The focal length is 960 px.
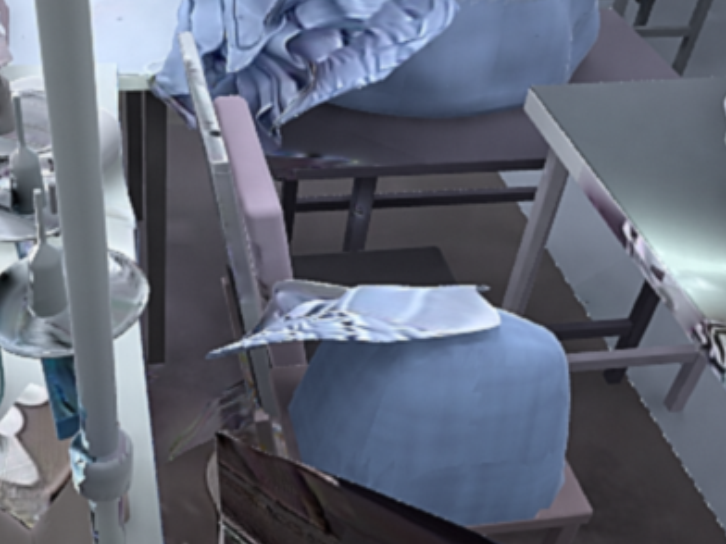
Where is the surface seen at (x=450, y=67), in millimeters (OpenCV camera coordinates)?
(144, -343, 1670)

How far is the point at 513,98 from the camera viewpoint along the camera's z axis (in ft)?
5.813

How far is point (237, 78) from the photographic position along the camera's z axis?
5.149 ft

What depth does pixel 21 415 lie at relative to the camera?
77.6cm

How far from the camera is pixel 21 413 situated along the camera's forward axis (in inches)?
30.61

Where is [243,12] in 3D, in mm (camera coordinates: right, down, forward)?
(-193, -414, 1543)

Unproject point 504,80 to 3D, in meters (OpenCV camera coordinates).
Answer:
(0.243, -0.334, 1.749)

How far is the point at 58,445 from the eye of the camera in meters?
0.748

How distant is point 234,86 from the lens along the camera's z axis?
61.82 inches

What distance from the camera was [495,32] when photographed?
1684mm

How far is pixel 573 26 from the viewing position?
5.909 ft

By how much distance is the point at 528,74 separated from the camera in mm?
1756
